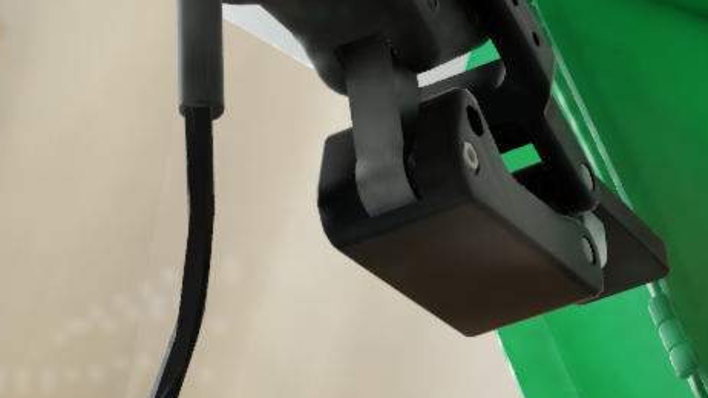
(1) Find the distance between the surface at <655, 262> and the camera. Report lengths in cm. Answer in JSON.
Solution: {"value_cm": 62.4}
(2) the surface at <589, 383> further from lens than the surface at <432, 277>
Answer in JSON.
Solution: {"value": true}
(3) Could you work out the distance between the surface at <604, 176> and the surface at <567, 339>, in cm? Answer in JSON.
Solution: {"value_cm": 7.7}
(4) Is the surface at <567, 339> less than 38 centimeters from the camera? Answer in JSON.
Solution: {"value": false}
(5) In this picture, how far from the camera is the surface at <673, 75>, in cm? Answer in JSON.
Solution: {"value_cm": 77.2}
(6) How far away from the viewer does the surface at <604, 176> sit, in cm? Answer in JSON.
Solution: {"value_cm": 73.3}
(7) Estimate how far from the lens the surface at <317, 52> is. Report lengths in cm. Answer in JSON.
Solution: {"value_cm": 55.2}
